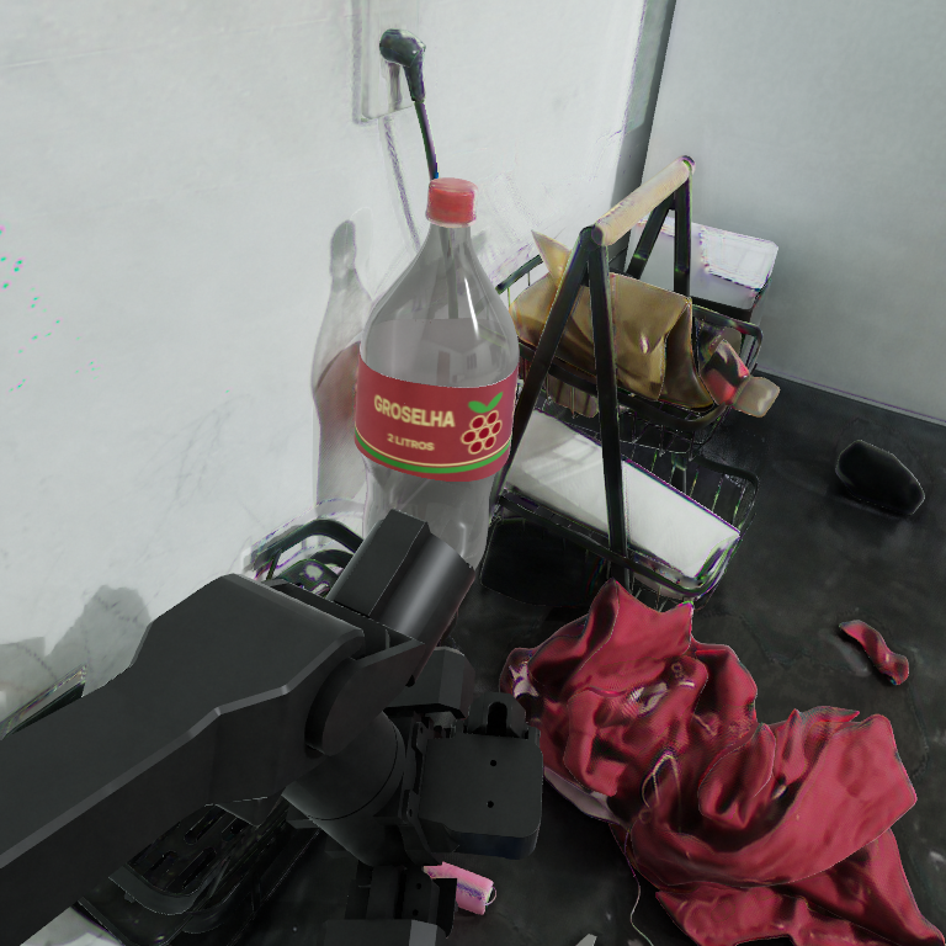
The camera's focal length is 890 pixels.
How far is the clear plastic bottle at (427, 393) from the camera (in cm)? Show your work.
Real span ~ 11.5 cm
Edges: (357, 386), (514, 402)
Apparent span = sqrt((514 - 357)**2 + (402 - 386)**2) = 158 px
Depth = focal length * real span / apparent span = 890 * 11.5 / 158 = 64.8 cm
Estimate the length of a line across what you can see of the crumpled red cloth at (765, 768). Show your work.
Real span ~ 19.0 cm
Edges: (623, 853), (859, 713)
Apparent span = sqrt((859 - 623)**2 + (853 - 713)**2) = 274 px
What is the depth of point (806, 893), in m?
0.541
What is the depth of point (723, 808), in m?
0.511
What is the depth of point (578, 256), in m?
0.589
